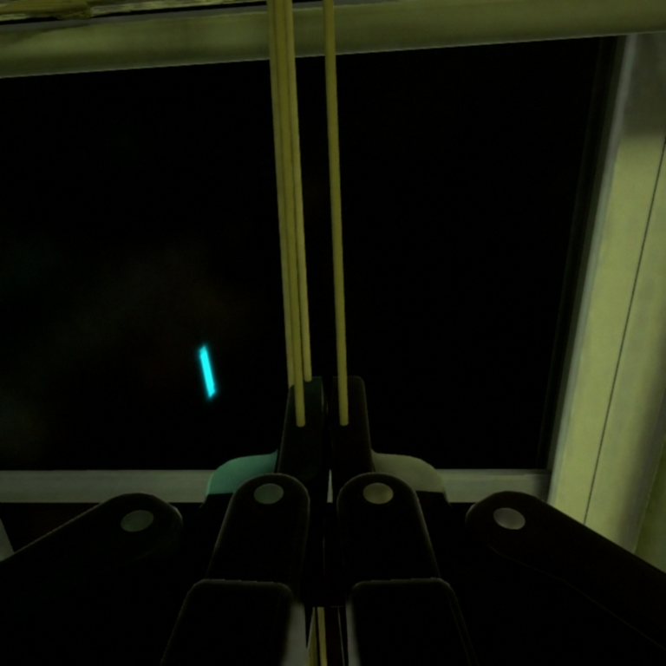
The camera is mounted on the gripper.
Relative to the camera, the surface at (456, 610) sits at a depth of 2.8 in.
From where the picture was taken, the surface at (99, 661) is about 3.8 in away.
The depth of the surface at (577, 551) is 3.4 in.
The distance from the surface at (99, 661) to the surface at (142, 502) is 1.0 in.
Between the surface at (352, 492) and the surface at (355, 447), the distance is 0.6 in.
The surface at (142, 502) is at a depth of 3.7 in.
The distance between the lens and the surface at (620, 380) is 9.2 in.
